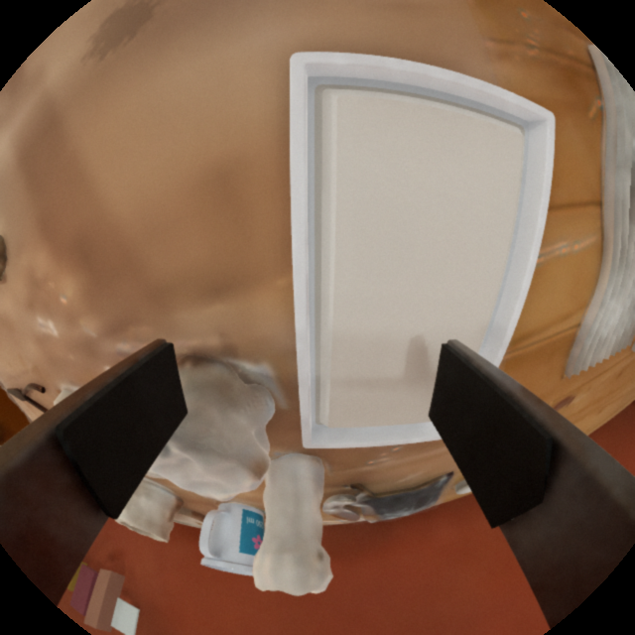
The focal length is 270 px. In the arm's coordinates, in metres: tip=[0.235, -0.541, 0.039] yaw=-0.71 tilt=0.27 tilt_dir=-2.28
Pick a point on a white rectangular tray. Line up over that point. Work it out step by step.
White rectangular tray: pixel (373, 296)
Going straight down, the gripper lands at: (307, 329)
Offset right in the image: about 0.028 m
Offset up in the image: about 0.013 m
Image right, in the arm's axes = (cos(yaw), sin(yaw)) = (cos(-0.71), sin(-0.71)) = (0.758, -0.652)
Image up, in the arm's axes = (-sin(yaw), cos(yaw)) = (0.652, 0.758)
Move = offset right * image right + offset up * image up = 0.028 * (0.758, -0.652) + 0.013 * (0.652, 0.758) = (0.030, -0.008) m
New position = tip + move = (0.235, -0.541) + (0.030, -0.008) = (0.265, -0.549) m
Distance to move = sqrt(0.030^2 + (-0.008)^2) = 0.031 m
Already lined up (within 0.02 m)? 0.031 >= 0.02, so no
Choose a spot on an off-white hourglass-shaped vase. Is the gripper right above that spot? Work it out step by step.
Off-white hourglass-shaped vase: pixel (296, 515)
Going straight down, the gripper lands at: (307, 329)
Offset right in the image: about -0.011 m
Offset up in the image: about -0.137 m
Image right, in the arm's axes = (cos(yaw), sin(yaw)) = (cos(-0.71), sin(-0.71)) = (0.758, -0.652)
Image up, in the arm's axes = (-sin(yaw), cos(yaw)) = (0.652, 0.758)
Move = offset right * image right + offset up * image up = -0.011 * (0.758, -0.652) + (-0.137) * (0.652, 0.758) = (-0.098, -0.097) m
New position = tip + move = (0.235, -0.541) + (-0.098, -0.097) = (0.137, -0.638) m
Distance to move = sqrt((-0.098)^2 + (-0.097)^2) = 0.138 m
Lined up (within 0.02 m)? 0.138 >= 0.02, so no
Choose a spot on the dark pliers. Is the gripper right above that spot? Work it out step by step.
Dark pliers: pixel (39, 389)
Going straight down, the gripper lands at: (307, 329)
Offset right in the image: about -0.295 m
Offset up in the image: about -0.090 m
Image right, in the arm's axes = (cos(yaw), sin(yaw)) = (cos(-0.71), sin(-0.71)) = (0.758, -0.652)
Image up, in the arm's axes = (-sin(yaw), cos(yaw)) = (0.652, 0.758)
Move = offset right * image right + offset up * image up = -0.295 * (0.758, -0.652) + (-0.090) * (0.652, 0.758) = (-0.282, 0.124) m
New position = tip + move = (0.235, -0.541) + (-0.282, 0.124) = (-0.047, -0.417) m
Distance to move = sqrt((-0.282)^2 + 0.124^2) = 0.308 m
Lined up (within 0.02 m)? 0.308 >= 0.02, so no
